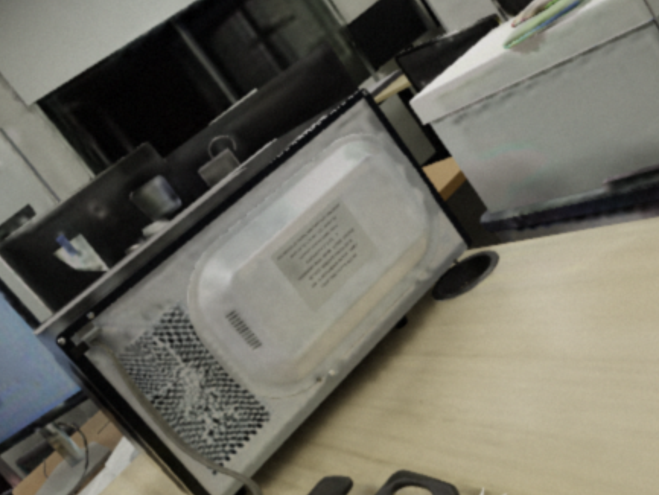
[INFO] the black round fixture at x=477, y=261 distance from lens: 87.0 cm
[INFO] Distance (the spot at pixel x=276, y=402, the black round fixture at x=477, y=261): 32.0 cm
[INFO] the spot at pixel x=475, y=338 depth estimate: 69.4 cm
